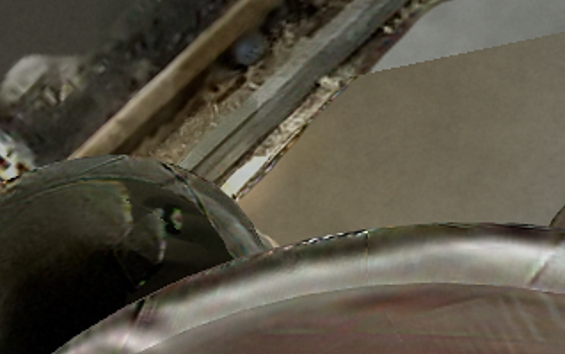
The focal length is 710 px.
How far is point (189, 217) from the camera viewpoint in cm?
78.2

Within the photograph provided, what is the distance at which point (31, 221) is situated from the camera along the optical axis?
2.502 feet

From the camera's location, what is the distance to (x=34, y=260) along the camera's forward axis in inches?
32.11

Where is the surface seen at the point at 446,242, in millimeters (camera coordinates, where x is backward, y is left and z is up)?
(-138, -31, -13)

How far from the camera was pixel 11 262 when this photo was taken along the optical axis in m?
0.798

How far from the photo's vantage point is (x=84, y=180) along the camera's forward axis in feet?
2.293

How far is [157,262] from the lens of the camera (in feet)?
2.926

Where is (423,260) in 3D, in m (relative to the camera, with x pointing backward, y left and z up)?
(-0.138, -0.027, -0.016)

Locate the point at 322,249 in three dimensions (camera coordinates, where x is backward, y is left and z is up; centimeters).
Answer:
(-14.8, -0.8, -1.5)

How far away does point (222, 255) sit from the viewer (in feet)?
2.843

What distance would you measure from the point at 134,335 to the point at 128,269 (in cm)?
75.8

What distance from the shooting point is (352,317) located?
0.148 meters

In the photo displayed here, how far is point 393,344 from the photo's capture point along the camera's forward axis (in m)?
0.152
